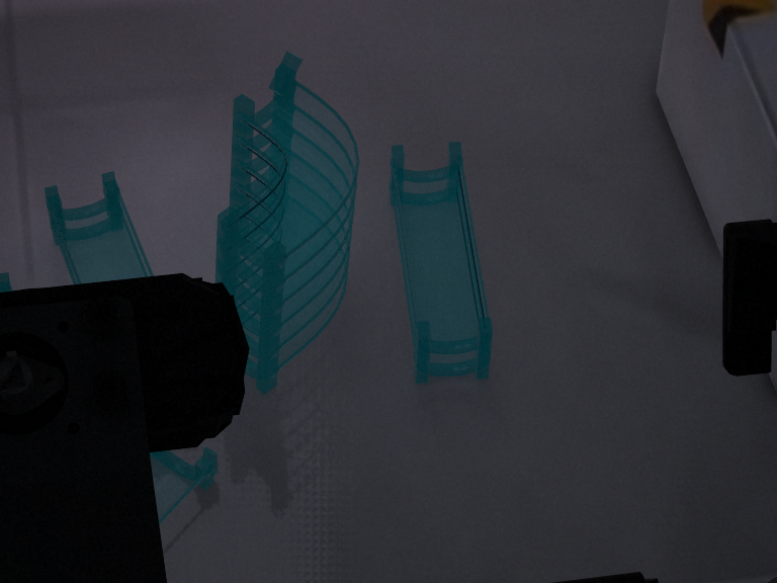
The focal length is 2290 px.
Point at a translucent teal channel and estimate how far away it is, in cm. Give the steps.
Position in the image: (105, 250)
Edges: (63, 245), (130, 219)
Size in the image = √((130 - 63)² + (245 - 219)²) = 72 px
Physical size ≈ 4.1 cm
Depth = focal length · physical size / size in the image = 2290 · 4.1 / 72 = 130.4 cm
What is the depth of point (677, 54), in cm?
133.6
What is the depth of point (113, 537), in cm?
46.3
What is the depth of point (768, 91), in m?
1.199
